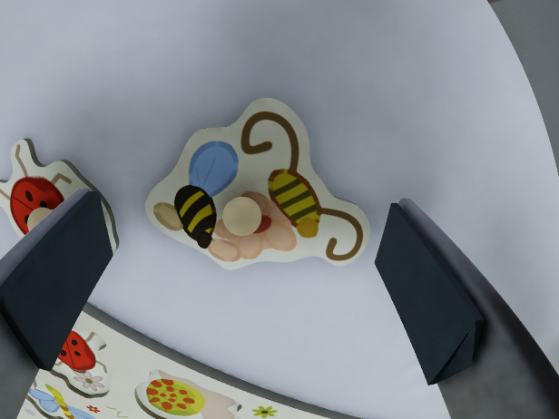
Which is nearest the camera out of the wooden insect puzzle board seen at 91,368 and the surface at 53,350?
Answer:
The surface at 53,350
Quick check: how far is the surface at 167,384 from the surface at 102,394? Round it.
Answer:
2 inches
From this vantage point, how far off is the surface at 103,206? Round it.
Answer:
4 inches
